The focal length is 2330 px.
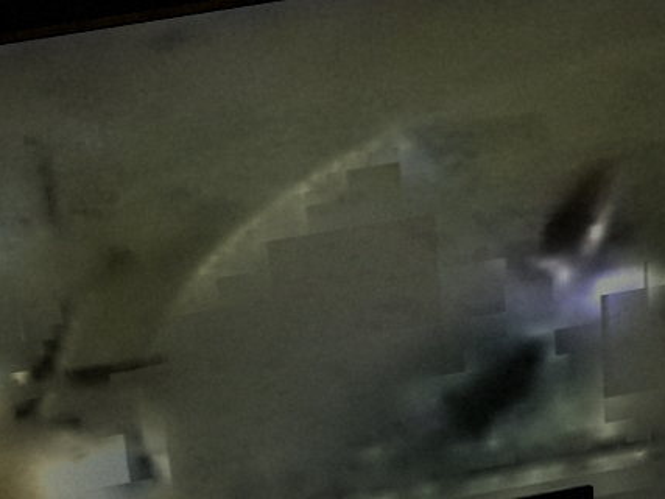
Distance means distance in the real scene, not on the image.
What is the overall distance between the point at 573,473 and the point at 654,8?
0.886 ft

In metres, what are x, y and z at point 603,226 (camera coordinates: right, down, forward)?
(0.136, -0.011, 1.173)

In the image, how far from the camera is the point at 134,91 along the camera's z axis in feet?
3.575

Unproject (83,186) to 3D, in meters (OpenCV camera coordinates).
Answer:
(-0.119, -0.030, 1.110)

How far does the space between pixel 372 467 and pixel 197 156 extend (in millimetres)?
211

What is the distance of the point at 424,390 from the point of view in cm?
120.4

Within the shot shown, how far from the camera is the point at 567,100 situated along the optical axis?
1.133 metres

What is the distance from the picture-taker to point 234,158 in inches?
43.96

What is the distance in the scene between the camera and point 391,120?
1.122m

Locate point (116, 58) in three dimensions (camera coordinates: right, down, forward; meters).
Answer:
(-0.100, -0.088, 1.080)

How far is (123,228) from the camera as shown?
3.691 feet

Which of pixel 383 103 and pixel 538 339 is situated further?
pixel 538 339

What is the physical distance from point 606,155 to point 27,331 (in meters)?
0.298

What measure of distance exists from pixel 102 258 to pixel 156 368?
7.1 centimetres

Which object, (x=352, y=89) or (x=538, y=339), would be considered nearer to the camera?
(x=352, y=89)

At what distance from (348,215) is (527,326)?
11.9cm

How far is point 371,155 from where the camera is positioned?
1.129 m

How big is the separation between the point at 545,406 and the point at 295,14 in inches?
10.58

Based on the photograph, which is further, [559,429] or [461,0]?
[559,429]

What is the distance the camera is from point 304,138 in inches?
44.01

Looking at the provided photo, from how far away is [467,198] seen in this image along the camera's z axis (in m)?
1.151
